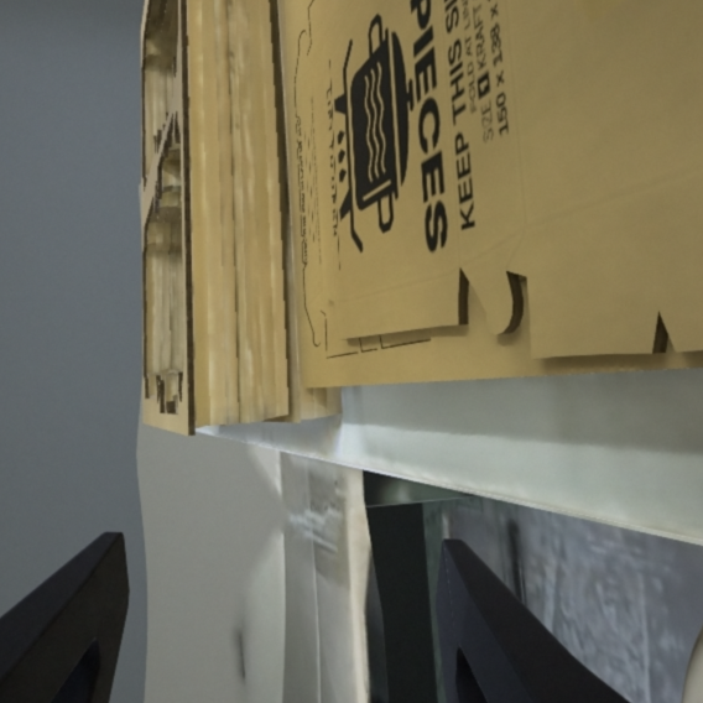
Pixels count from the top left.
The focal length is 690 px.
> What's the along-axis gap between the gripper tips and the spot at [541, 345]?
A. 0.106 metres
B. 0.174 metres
A
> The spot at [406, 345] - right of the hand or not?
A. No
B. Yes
B
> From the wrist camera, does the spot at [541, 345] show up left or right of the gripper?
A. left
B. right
B
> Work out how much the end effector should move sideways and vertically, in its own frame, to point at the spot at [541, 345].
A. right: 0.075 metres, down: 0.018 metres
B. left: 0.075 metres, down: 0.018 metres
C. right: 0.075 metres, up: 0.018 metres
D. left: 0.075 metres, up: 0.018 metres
A
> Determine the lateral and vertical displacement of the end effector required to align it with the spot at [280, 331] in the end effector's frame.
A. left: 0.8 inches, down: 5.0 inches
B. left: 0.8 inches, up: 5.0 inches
A
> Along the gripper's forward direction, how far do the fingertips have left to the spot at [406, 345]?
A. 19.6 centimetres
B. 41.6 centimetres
A
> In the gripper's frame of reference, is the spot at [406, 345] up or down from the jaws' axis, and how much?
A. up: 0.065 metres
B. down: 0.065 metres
B
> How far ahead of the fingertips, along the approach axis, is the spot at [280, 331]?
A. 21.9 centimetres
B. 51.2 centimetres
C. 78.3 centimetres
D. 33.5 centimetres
D
